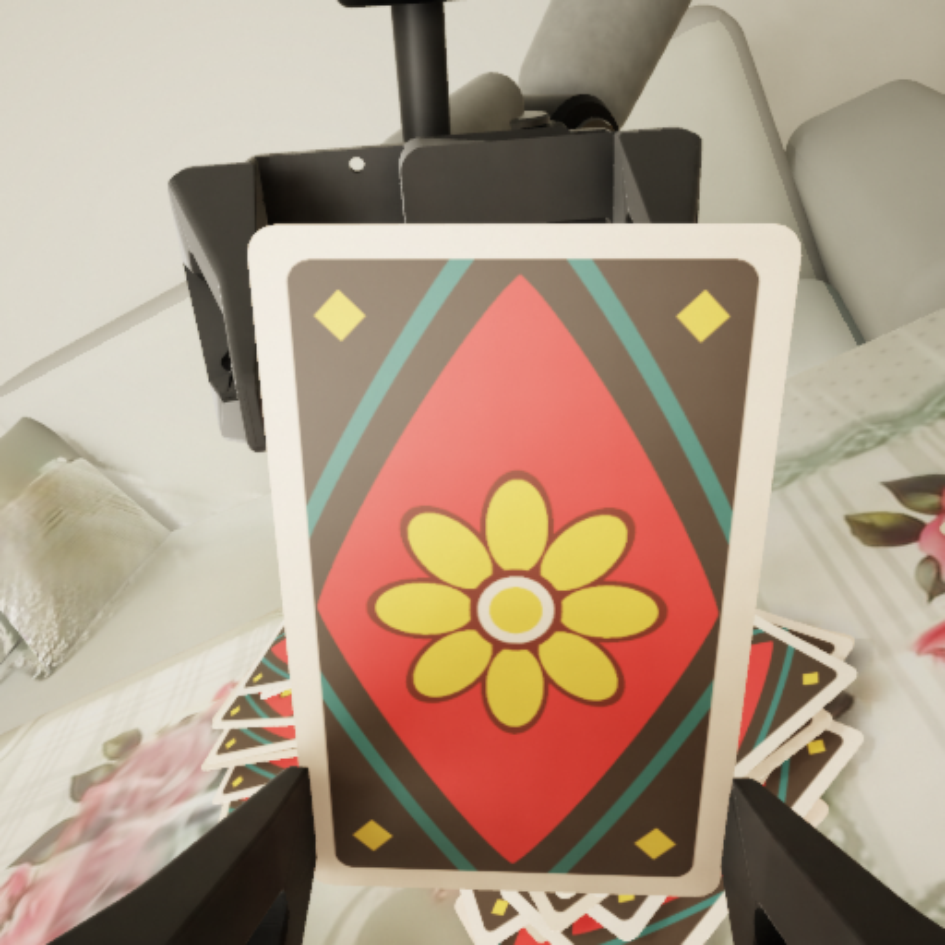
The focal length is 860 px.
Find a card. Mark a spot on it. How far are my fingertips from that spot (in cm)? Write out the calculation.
Where the fingertips would meet: at (517, 810), depth ≈ 11.1 cm
Card: at (515, 381), depth ≈ 8.9 cm
Ahead = object depth − fingertip depth = 8.9 − 11.1 = -2.2 cm
Right of the fingertips ≈ -0.1 cm
Down from the fingertips ≈ -5.3 cm
Straight-line distance = √(ahead² + right² + down²) = √((-2.2)² + (-0.1)² + (-5.3)²) = 5.7 cm
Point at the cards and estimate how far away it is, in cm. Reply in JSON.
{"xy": [231, 742], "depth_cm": 34.0}
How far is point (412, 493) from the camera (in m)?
0.094
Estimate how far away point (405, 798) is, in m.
0.110
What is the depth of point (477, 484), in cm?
9.3
